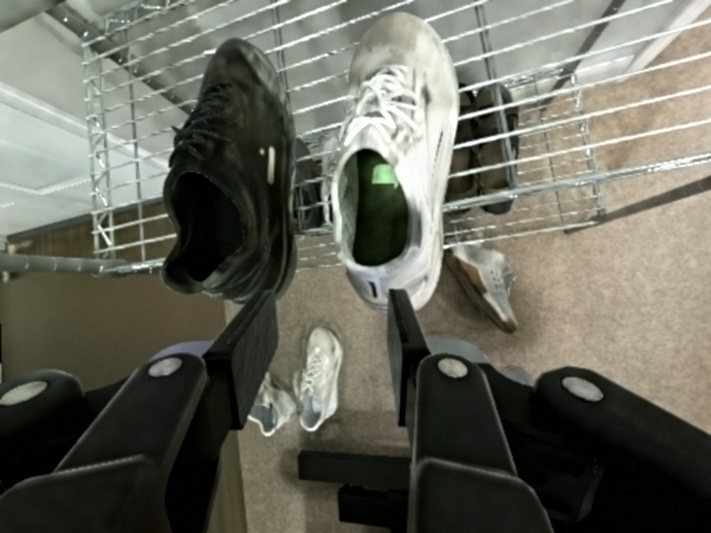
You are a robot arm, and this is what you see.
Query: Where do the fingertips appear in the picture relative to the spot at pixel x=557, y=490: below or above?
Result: Above.
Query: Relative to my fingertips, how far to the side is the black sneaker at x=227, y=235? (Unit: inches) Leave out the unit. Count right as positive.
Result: -5.5
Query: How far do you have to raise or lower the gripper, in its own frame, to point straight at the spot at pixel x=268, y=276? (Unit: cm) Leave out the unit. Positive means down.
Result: 5.0
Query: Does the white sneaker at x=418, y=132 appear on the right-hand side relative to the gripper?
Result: Yes.
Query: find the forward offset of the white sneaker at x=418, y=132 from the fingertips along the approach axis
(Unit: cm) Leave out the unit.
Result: 15.1
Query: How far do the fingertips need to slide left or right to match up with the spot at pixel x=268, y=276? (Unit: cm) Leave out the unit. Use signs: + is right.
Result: -8.2
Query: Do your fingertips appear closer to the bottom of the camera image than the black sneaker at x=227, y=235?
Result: Yes.
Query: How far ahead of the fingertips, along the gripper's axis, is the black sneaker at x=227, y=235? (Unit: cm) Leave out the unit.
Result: 22.0
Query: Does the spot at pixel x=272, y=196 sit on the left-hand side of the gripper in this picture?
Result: Yes.
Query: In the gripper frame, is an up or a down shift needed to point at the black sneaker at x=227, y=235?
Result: down
